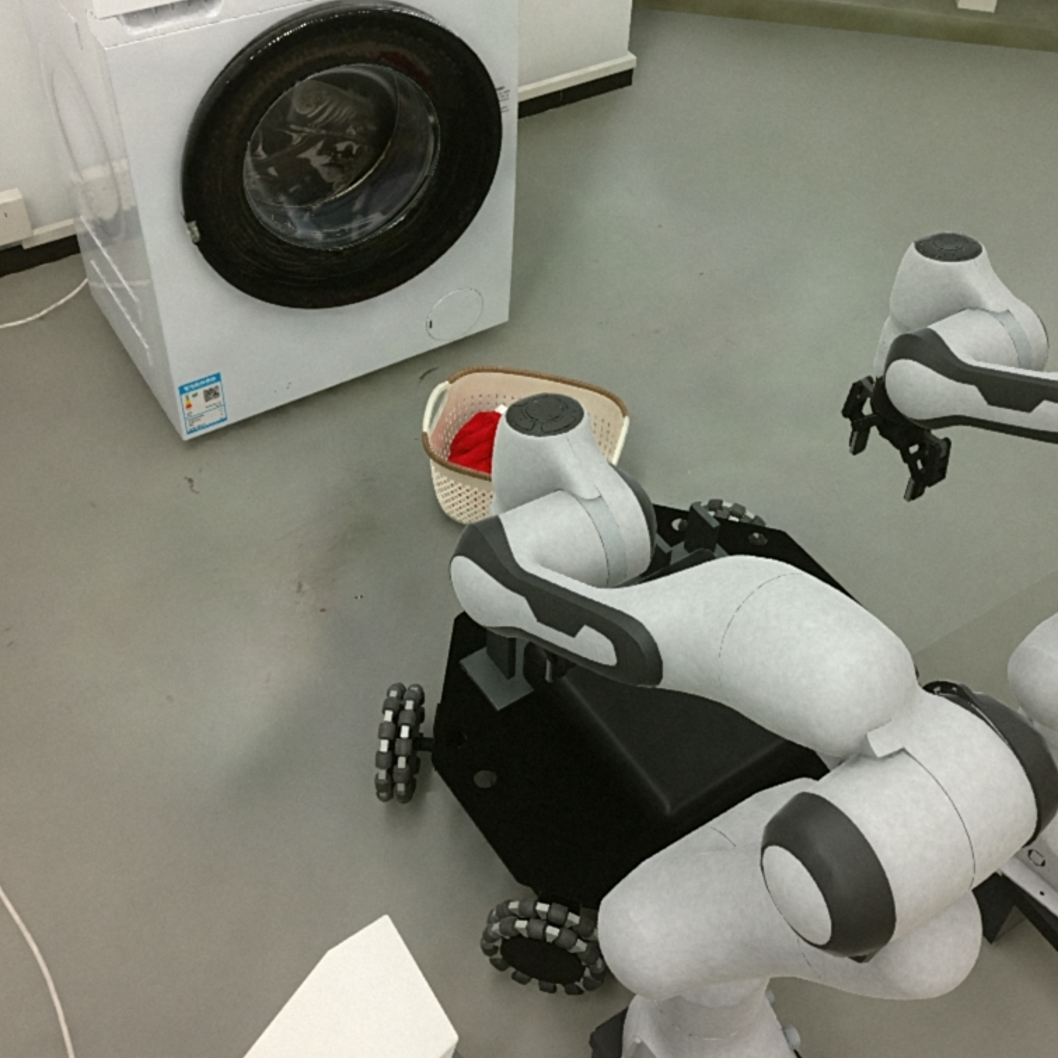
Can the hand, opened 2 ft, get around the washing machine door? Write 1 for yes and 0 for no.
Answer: 1
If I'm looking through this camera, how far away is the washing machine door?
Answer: about 6.4 ft
